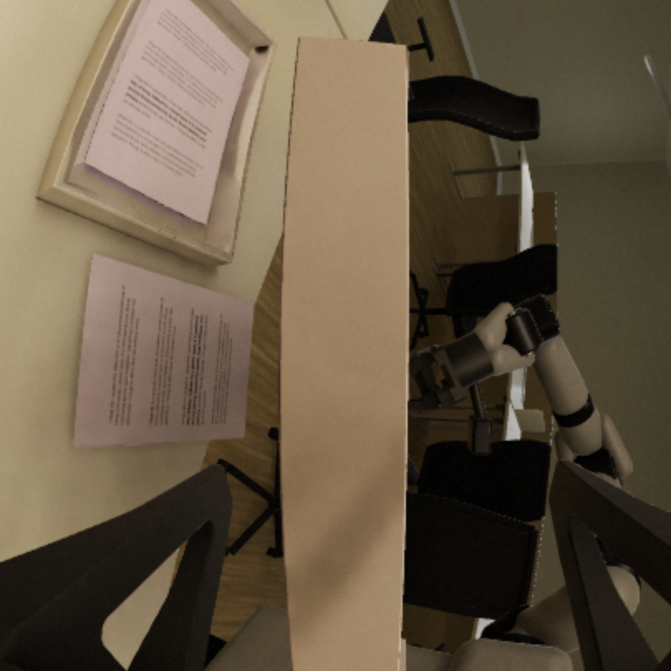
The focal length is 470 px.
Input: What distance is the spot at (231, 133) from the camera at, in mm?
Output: 650mm
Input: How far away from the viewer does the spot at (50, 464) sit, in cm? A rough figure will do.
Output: 43cm
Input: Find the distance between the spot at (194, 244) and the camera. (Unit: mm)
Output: 555mm
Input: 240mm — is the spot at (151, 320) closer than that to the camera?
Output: nope
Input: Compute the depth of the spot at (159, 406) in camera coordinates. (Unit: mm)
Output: 559mm
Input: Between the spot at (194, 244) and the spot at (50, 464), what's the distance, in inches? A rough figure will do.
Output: 12in
